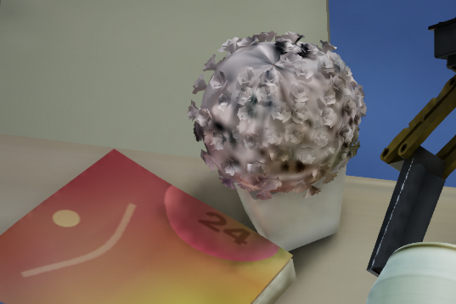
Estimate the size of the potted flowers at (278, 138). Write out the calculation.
True size ≈ 12.5 cm
Opposite edges: (187, 115), (352, 157)
Size in the image = √((352 - 187)² + (157 - 115)²) = 170 px
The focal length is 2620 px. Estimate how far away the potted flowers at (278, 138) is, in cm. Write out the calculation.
Depth = focal length · true size / size in the image = 2620 · 12.5 / 170 = 192.6 cm
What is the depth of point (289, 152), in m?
1.840
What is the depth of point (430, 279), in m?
1.286
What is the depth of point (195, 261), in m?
1.916
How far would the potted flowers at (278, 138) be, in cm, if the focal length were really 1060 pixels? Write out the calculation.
Depth = focal length · true size / size in the image = 1060 · 12.5 / 170 = 77.9 cm
